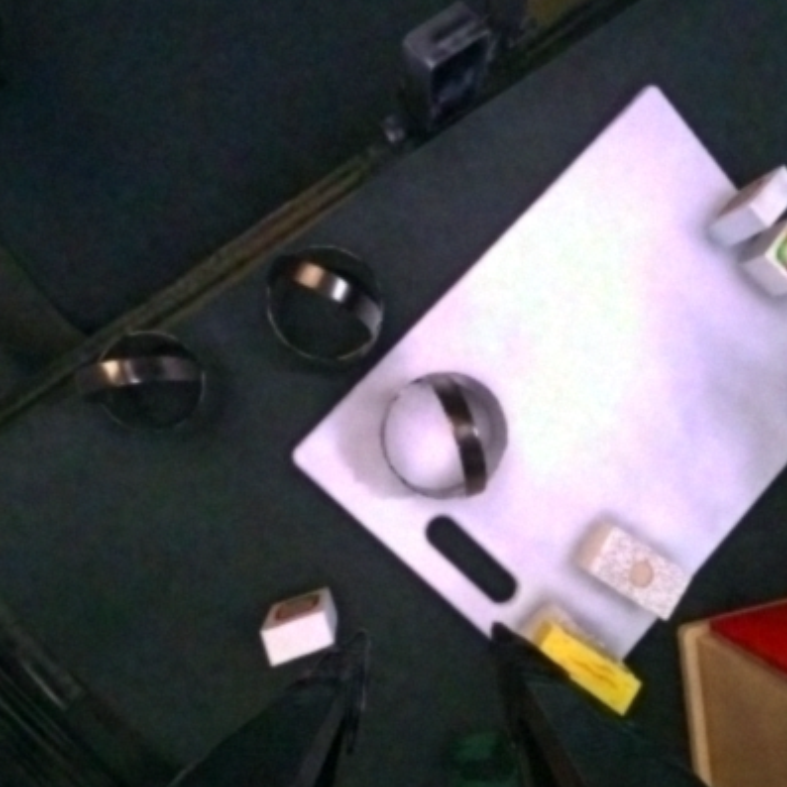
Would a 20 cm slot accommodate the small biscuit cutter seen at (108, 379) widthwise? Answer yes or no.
yes
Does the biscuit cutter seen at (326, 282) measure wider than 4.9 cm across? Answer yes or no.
yes
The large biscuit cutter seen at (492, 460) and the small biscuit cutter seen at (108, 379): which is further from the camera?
the large biscuit cutter
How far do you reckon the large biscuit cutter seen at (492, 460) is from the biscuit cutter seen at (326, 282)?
14.3 cm
